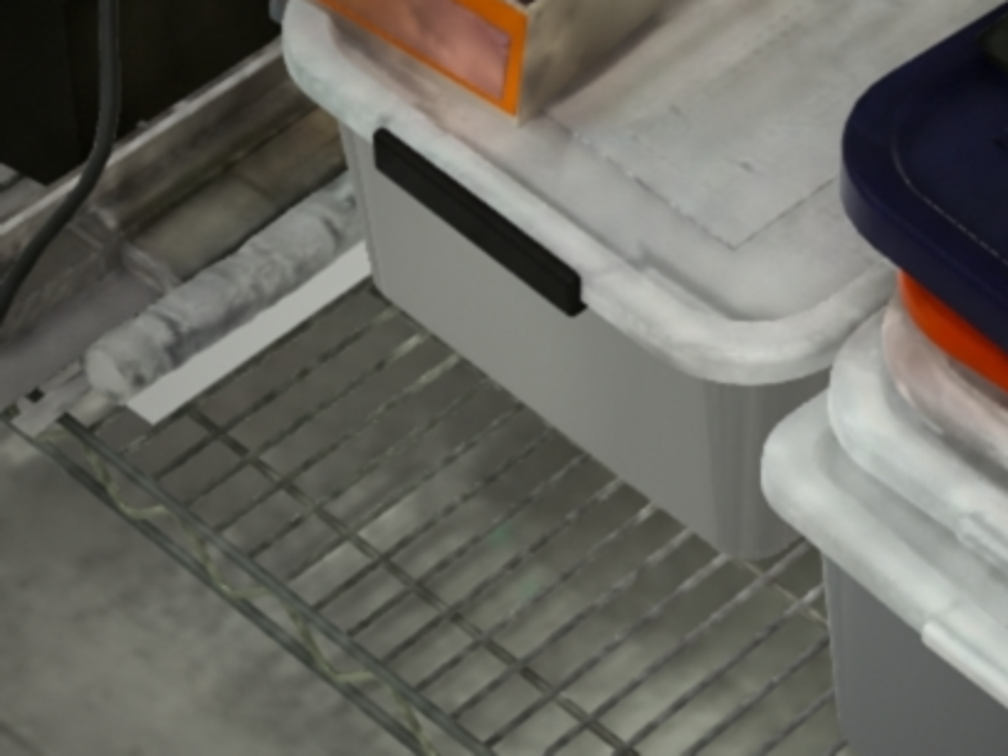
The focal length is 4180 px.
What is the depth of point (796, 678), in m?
1.86
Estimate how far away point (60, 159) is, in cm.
185.0
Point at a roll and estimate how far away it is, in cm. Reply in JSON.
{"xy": [310, 270], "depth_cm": 179.3}
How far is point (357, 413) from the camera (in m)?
1.97
